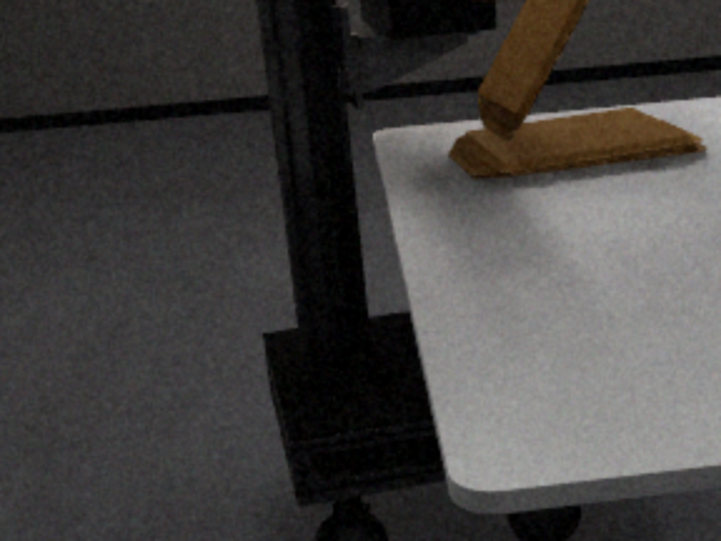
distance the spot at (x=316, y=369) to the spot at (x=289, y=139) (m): 0.44
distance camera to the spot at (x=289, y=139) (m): 2.13
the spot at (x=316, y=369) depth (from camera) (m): 2.27
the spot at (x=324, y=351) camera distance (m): 2.25
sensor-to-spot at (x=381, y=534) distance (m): 2.22
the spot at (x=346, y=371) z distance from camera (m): 2.26
